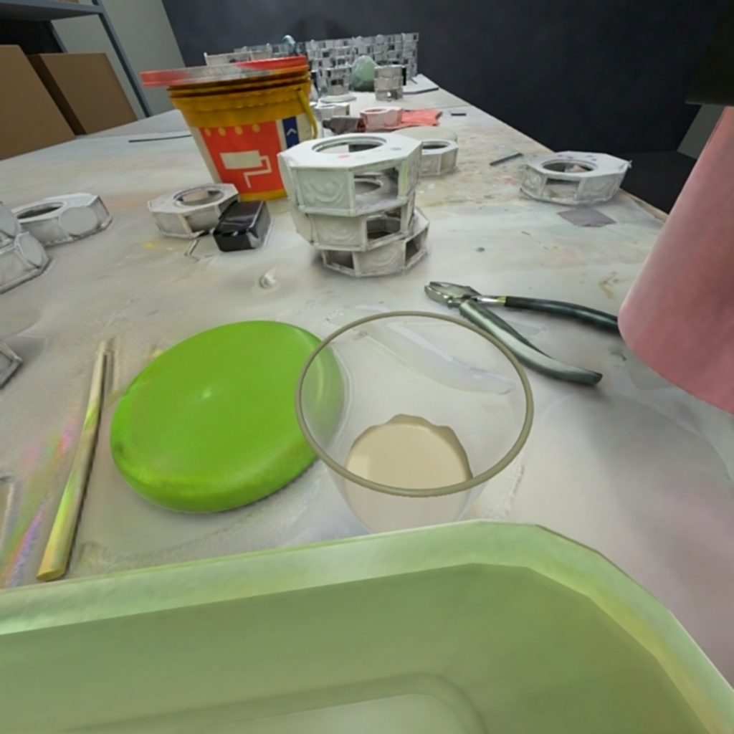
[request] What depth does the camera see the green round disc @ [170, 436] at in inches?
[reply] 6.6 inches
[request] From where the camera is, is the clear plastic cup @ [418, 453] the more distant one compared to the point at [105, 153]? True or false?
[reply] false
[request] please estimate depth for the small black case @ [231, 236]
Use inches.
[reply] 14.2 inches
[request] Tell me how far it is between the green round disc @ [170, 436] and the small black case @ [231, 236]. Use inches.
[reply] 11.0 inches
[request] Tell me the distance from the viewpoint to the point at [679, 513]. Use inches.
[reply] 5.7 inches
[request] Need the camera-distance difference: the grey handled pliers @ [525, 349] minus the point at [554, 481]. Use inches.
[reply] 2.1 inches
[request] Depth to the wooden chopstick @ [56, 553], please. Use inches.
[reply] 5.7 inches
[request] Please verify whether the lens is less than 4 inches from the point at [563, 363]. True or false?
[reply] false
